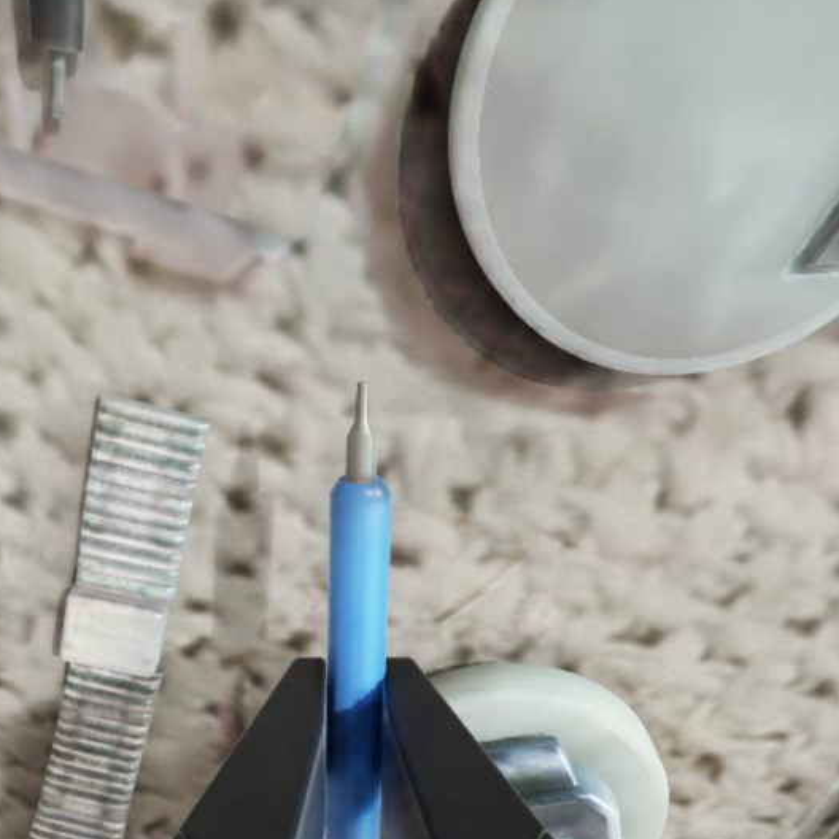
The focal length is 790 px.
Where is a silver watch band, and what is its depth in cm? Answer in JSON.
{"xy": [164, 445], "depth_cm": 11.0}
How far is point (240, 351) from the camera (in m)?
0.107
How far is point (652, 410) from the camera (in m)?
0.110
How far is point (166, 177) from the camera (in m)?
0.097
